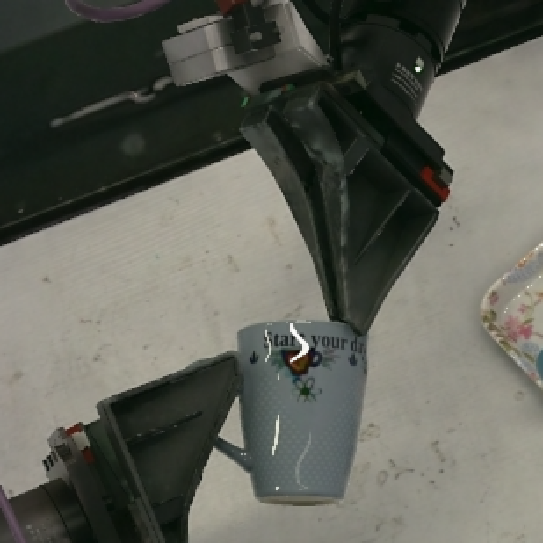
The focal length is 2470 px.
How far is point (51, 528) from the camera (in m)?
1.221
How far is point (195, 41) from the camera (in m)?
1.232
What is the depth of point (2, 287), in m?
1.662
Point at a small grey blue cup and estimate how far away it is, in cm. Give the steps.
Pixel: (306, 427)
Opposite edges: (276, 503), (306, 320)
Span in pixels = √((306 - 276)² + (503 - 320)²) = 185 px
Real span ≈ 9.9 cm
Depth = focal length · real span / span in pixels = 2470 · 9.9 / 185 = 132.2 cm
